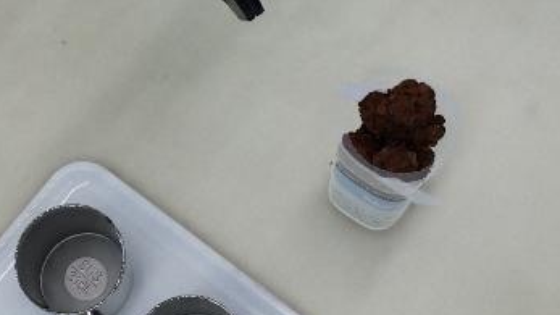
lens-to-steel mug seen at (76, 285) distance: 0.823 m
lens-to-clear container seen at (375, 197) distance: 0.752 m
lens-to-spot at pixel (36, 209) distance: 0.835 m
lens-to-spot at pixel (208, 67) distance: 0.888 m
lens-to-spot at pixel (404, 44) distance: 0.898 m
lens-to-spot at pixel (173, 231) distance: 0.833 m
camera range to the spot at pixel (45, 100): 0.875 m
